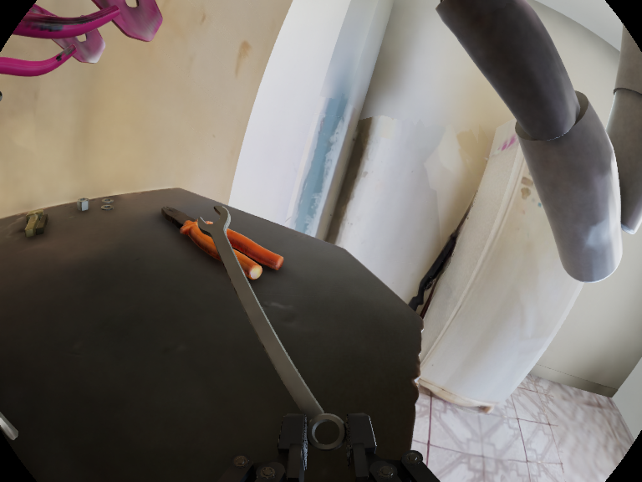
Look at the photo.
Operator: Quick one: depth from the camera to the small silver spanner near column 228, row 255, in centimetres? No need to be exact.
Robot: about 13 centimeters
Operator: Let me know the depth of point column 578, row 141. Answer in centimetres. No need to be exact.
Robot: about 10 centimeters
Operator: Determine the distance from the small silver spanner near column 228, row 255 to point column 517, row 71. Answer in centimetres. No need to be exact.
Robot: about 21 centimeters
